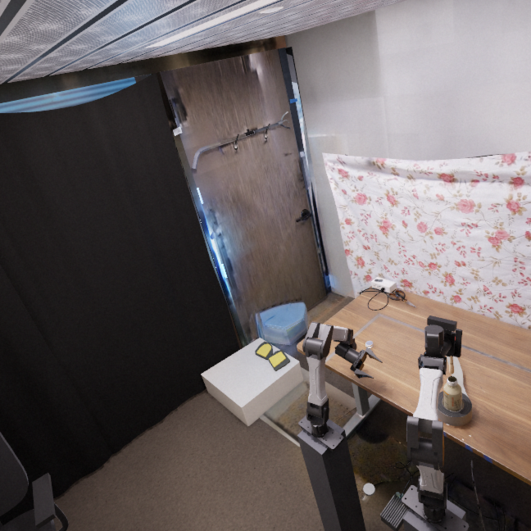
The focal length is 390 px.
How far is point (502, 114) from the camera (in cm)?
221.1
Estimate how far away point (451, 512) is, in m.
1.231
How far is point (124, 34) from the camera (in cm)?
127.0
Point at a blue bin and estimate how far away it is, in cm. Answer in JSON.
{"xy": [291, 323], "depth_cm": 304.7}
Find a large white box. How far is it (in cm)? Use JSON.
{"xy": [247, 382], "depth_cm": 289.0}
